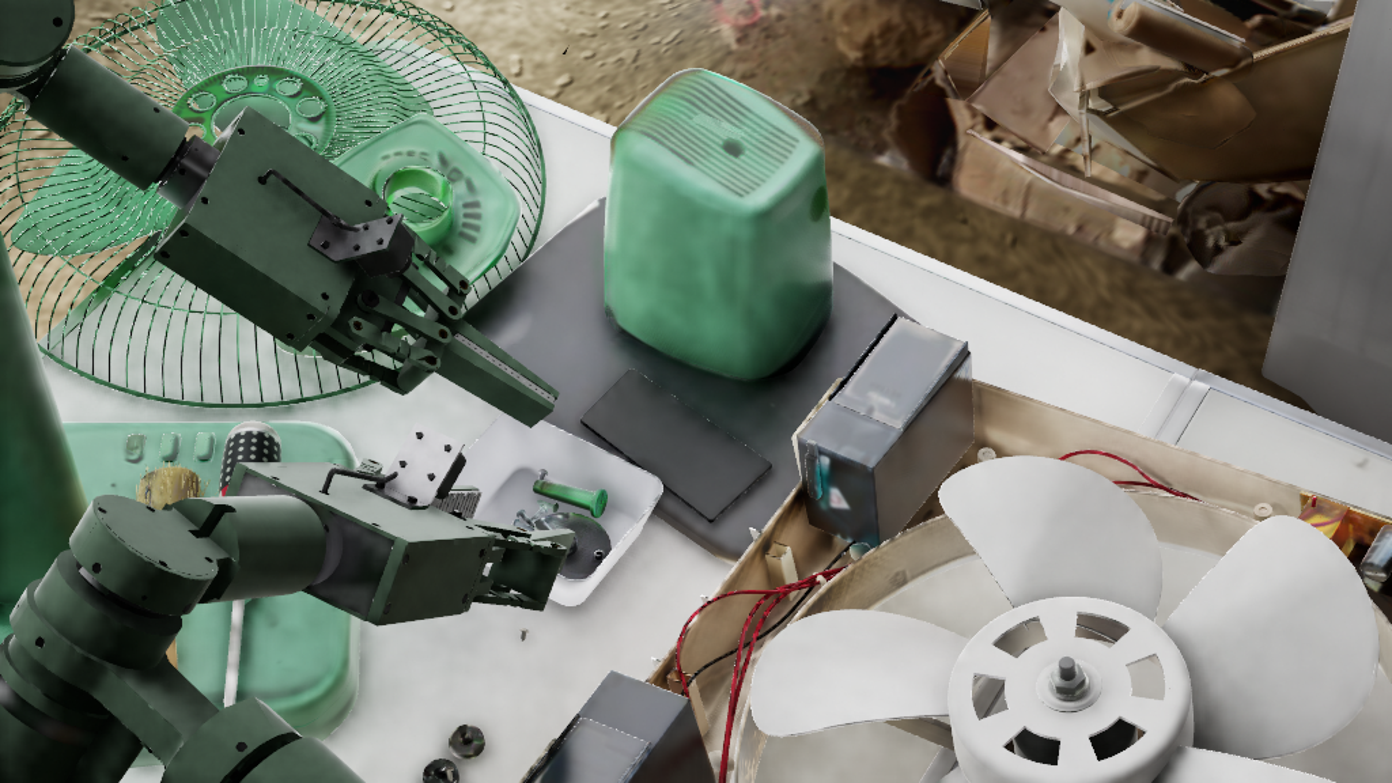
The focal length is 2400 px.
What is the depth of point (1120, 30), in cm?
191.4
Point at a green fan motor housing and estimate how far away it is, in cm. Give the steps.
Location: (714, 230)
Edge pixels: (718, 73), (718, 371)
Span in pixels = 371 - 73 = 298 px
True span ≈ 17.3 cm
Distance from the camera = focal length × true span / span in pixels = 2400 × 17.3 / 298 = 139.3 cm
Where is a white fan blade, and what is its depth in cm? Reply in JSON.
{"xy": [1236, 655], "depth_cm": 109.9}
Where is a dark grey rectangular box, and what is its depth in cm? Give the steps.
Location: (878, 449)
Edge pixels: (814, 526), (963, 341)
Span in pixels = √((963 - 814)² + (526 - 341)²) = 238 px
True span ≈ 12.6 cm
Distance from the camera = focal length × true span / span in pixels = 2400 × 12.6 / 238 = 127.1 cm
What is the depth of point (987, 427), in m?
1.314
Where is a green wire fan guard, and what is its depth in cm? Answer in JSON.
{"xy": [204, 117], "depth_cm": 147.7}
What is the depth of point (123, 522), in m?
0.923
